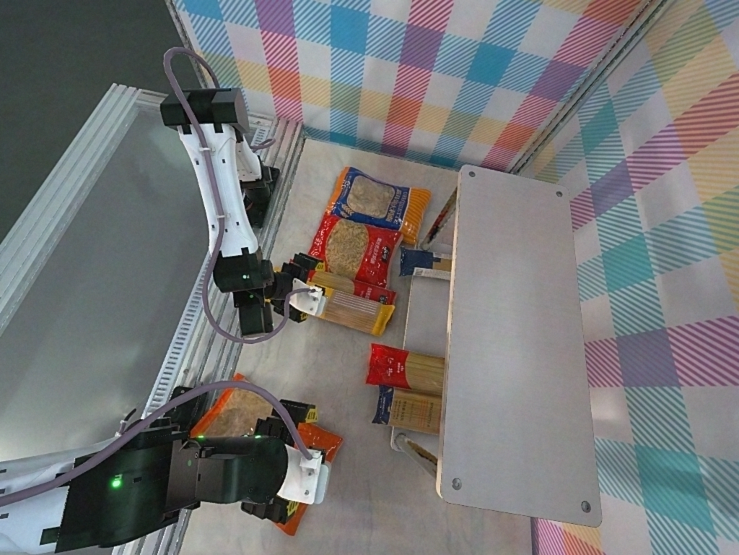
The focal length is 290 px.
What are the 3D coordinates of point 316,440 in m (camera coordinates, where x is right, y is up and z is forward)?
(-0.112, -0.342, 0.614)

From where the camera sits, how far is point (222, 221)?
0.416 meters

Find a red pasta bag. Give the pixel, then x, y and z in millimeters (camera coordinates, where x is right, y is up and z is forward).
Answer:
(348,241), at (-55, 96, 780)

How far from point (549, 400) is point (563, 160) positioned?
67.3cm

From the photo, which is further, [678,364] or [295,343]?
[295,343]

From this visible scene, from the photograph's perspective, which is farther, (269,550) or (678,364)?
(269,550)

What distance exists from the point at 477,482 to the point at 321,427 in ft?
1.302

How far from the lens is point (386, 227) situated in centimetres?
80.4

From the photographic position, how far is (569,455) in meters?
0.365

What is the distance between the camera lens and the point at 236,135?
471mm

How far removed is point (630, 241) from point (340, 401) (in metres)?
0.670

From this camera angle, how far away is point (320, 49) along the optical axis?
2.438 feet

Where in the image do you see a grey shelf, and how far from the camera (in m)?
[519, 321], 0.422 m

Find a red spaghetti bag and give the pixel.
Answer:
(405, 371)

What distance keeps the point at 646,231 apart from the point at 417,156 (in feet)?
2.246

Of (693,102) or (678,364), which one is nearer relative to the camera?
(678,364)

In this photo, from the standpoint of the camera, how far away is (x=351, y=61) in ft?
2.491

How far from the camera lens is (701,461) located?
1.271 feet

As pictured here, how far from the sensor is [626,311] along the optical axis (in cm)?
52.7

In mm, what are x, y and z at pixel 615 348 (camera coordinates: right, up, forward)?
(451, -130, 535)
